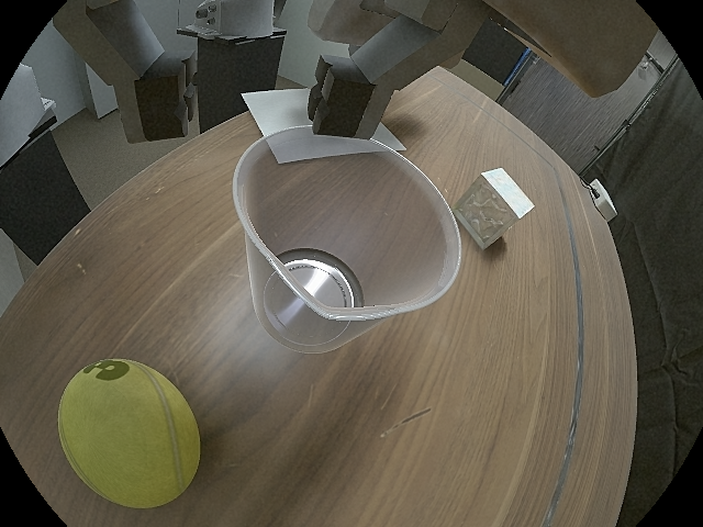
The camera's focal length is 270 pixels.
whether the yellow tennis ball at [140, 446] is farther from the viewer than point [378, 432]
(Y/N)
N.
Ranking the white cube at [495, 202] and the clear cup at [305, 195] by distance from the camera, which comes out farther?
The white cube.
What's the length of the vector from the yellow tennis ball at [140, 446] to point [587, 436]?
37.2 centimetres.
